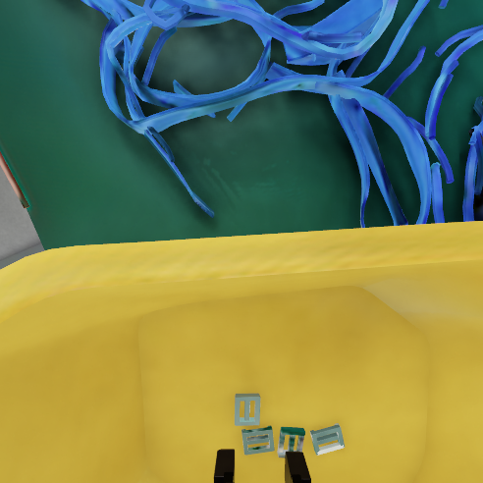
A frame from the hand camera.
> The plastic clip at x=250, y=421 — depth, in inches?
8.4 in
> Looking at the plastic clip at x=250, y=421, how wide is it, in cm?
1.6 cm
